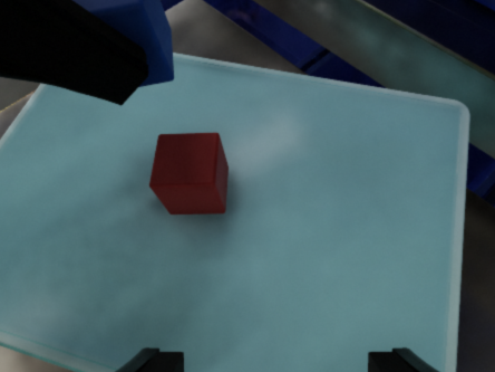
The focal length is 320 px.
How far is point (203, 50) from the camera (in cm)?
39.9
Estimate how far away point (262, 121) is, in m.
0.220
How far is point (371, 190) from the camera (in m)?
0.195
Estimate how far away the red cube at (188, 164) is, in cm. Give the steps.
Physical size ≈ 4.6 cm
Endpoints: (188, 133), (188, 214)
Size in pixels = 214 − 133 = 81 px
Depth = focal length × physical size / size in pixels = 320 × 4.6 / 81 = 18.2 cm
